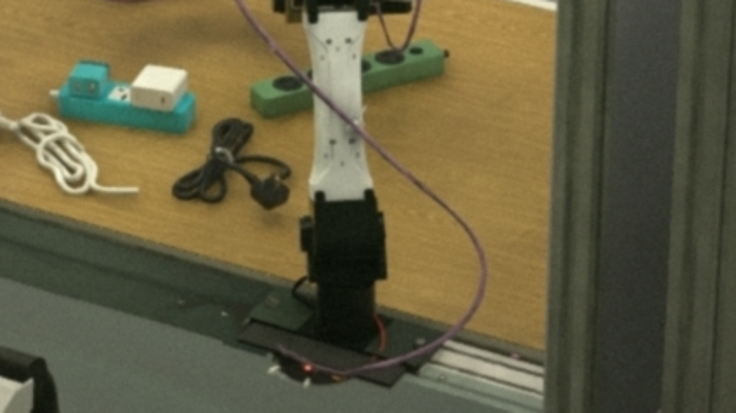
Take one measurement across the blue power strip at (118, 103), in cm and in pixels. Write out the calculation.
Physical size ≈ 17.6 cm
Opposite edges: (50, 93), (195, 115)
Size in pixels = sqrt((195 - 50)^2 + (115 - 93)^2) = 147 px
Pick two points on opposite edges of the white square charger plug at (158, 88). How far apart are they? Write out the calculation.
Physical size ≈ 6.5 cm
Opposite edges: (130, 86), (185, 90)
Size in pixels = sqrt((185 - 130)^2 + (90 - 86)^2) = 55 px
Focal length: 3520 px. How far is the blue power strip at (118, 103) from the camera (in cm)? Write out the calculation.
Distance = focal length * physical size / size in pixels = 3520 * 17.6 / 147 = 421.4 cm
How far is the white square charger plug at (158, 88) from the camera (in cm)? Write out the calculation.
Distance = focal length * physical size / size in pixels = 3520 * 6.5 / 55 = 416.0 cm
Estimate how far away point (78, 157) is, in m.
3.975
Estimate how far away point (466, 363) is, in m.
3.634
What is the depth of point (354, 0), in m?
3.604
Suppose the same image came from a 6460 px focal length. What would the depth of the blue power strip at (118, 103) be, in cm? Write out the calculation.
Distance = focal length * physical size / size in pixels = 6460 * 17.6 / 147 = 773.4 cm
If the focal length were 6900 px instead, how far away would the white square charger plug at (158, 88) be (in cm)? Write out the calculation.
Distance = focal length * physical size / size in pixels = 6900 * 6.5 / 55 = 815.5 cm
